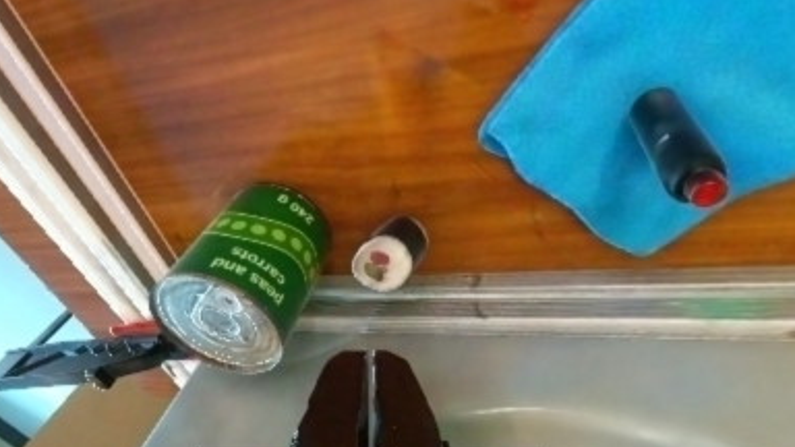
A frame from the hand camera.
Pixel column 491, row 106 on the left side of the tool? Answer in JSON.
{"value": false}
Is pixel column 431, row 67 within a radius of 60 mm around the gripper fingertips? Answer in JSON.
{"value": false}
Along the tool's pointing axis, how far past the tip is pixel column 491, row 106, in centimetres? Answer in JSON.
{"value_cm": 7}
